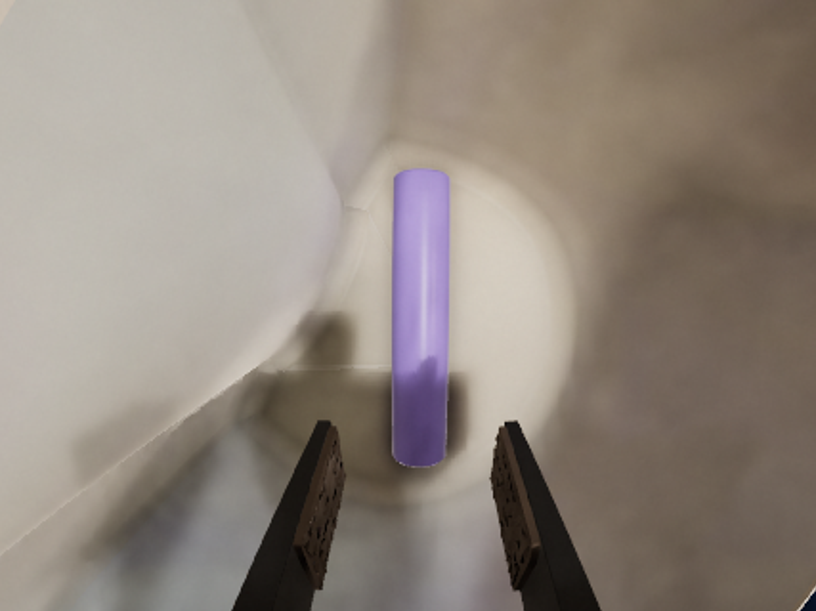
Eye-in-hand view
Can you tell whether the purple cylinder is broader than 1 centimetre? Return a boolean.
true

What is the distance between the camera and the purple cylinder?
Its depth is about 19.2 centimetres.

